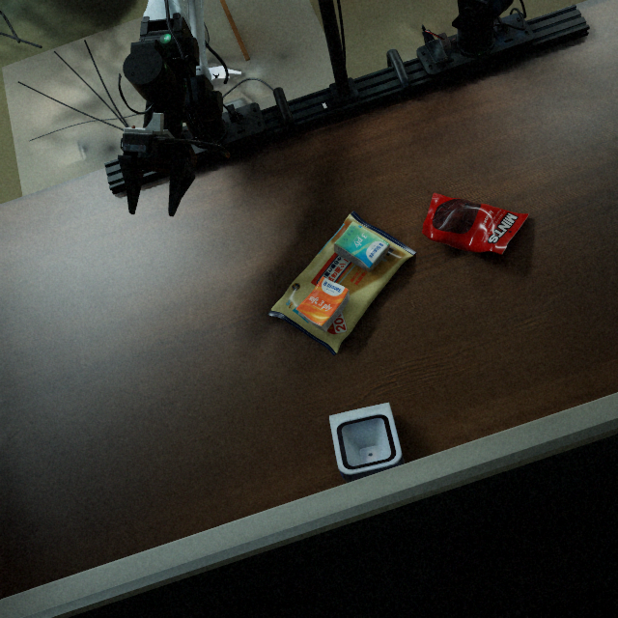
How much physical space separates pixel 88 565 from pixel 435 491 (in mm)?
622

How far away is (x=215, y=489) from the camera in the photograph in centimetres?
117.4

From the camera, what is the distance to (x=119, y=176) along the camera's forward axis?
4.730 feet

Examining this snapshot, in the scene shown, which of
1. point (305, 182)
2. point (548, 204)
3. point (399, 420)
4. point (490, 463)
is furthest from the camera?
point (305, 182)

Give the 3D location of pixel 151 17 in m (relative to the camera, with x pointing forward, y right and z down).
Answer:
(1.203, -0.237, -0.437)

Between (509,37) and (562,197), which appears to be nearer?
(562,197)

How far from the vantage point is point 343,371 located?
4.016 ft

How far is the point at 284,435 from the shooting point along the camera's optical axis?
1.193 meters

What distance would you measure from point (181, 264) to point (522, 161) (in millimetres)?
600

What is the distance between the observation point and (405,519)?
2.479 ft

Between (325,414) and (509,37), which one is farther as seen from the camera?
(509,37)

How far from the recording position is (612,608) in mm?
1018

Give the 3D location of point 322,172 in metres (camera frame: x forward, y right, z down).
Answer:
(1.398, 0.023, -0.238)

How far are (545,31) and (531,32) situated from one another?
0.107 feet

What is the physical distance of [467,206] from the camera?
50.04 inches

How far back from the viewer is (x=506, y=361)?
1.188 metres

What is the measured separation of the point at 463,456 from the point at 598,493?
0.413 feet
